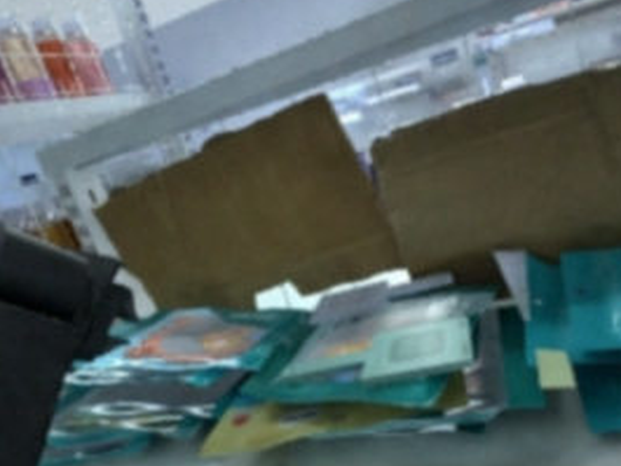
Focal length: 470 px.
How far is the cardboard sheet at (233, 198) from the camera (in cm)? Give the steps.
Real size ≈ 23.1 cm
Edge pixels: (209, 138), (271, 290)
Size in the image = √((271 - 209)² + (290 - 138)²) = 164 px
Distance = focal length · real size / size in the image = 470 · 23.1 / 164 = 66.2 cm
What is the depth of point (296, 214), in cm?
62.6
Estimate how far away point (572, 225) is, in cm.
52.7
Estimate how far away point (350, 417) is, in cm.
38.6
